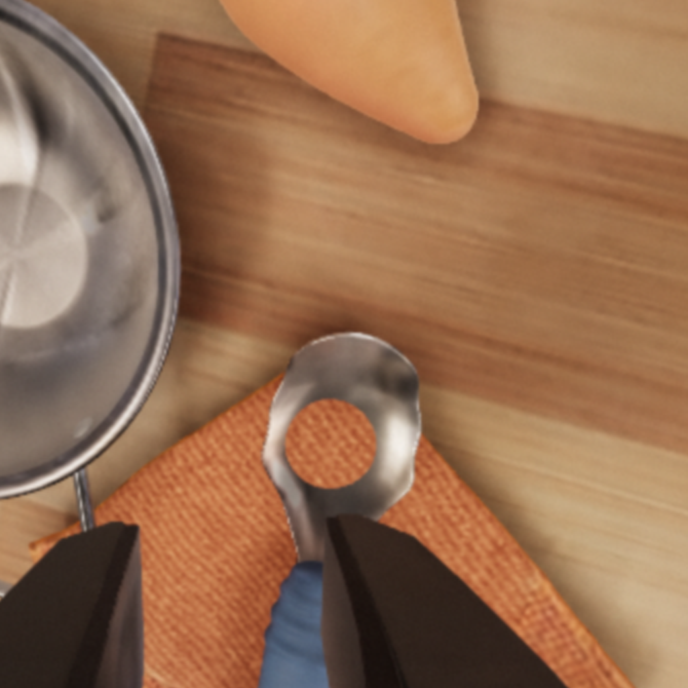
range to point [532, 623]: 13 centimetres.
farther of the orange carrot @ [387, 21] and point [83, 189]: Point [83, 189].
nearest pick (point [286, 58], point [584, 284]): Point [286, 58].
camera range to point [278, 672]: 11 centimetres.
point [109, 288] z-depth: 11 centimetres.
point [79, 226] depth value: 11 centimetres.
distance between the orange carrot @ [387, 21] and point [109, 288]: 8 centimetres.
